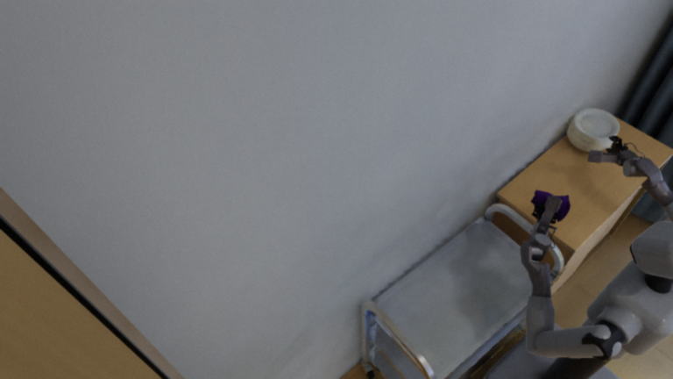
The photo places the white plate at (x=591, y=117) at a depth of 233 centimeters.
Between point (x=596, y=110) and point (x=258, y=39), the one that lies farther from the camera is point (x=596, y=110).
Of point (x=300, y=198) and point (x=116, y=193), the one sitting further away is point (x=300, y=198).
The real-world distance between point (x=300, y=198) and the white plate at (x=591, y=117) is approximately 173 centimeters.
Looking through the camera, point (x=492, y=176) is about 211 centimeters away.
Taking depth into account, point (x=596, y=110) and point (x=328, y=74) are 182 centimeters apart.
